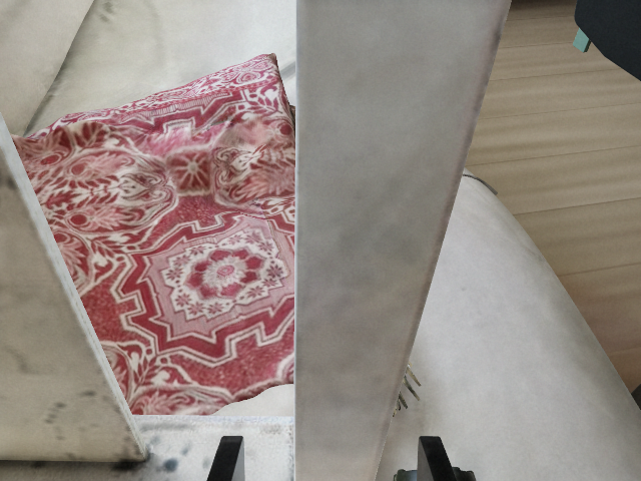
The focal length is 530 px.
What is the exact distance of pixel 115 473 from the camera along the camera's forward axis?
207mm

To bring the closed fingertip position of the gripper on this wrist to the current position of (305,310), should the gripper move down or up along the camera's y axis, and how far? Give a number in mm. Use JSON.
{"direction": "up", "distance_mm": 57}

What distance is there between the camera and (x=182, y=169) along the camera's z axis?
1.780 ft

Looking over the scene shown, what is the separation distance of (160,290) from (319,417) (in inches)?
13.54

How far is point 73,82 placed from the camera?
0.947 meters

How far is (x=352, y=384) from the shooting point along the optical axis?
5.77 inches

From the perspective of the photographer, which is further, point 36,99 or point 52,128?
point 36,99

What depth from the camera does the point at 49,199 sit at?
1.695ft

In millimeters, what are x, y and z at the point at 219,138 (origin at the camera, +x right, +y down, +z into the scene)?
(-104, -105, 552)

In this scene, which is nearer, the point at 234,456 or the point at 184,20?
the point at 234,456

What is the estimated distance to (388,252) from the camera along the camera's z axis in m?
0.109

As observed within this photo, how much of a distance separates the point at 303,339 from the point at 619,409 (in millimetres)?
459

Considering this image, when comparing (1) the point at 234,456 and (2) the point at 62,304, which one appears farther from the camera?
(1) the point at 234,456

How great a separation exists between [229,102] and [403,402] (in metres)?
0.351

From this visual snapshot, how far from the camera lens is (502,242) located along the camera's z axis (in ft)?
1.968

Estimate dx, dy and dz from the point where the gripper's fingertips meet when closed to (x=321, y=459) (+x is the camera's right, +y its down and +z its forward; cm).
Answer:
(-0.3, 0.3, 0.1)

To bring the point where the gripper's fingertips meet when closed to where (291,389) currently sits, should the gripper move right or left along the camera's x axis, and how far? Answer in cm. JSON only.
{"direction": "left", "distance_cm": 2.7}

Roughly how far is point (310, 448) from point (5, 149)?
12.6 centimetres

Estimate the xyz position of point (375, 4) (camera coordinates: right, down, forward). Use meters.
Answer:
(0.008, -0.033, 0.074)

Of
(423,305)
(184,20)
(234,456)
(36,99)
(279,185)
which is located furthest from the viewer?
(184,20)

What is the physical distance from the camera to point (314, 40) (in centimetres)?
7.7

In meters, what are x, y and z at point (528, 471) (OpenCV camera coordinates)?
(0.166, 0.185, 0.426)

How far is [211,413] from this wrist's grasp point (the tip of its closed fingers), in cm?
26.7

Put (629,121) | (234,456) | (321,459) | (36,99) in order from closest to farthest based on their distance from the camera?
(234,456) < (321,459) < (36,99) < (629,121)

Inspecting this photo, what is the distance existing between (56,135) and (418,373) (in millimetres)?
431

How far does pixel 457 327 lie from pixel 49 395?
41.6 cm

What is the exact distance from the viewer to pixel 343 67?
8.0cm
